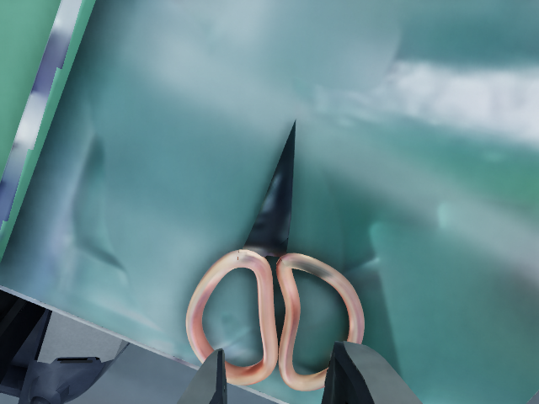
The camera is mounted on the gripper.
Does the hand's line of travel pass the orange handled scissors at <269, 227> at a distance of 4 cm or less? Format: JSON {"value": true}
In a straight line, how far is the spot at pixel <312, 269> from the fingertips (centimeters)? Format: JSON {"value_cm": 4.2}
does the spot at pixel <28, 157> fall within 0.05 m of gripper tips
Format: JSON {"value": false}
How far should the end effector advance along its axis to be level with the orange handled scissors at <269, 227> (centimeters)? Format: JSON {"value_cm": 4.6}
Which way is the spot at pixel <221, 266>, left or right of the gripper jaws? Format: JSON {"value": "left"}
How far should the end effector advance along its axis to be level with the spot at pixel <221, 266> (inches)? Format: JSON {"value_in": 1.5}
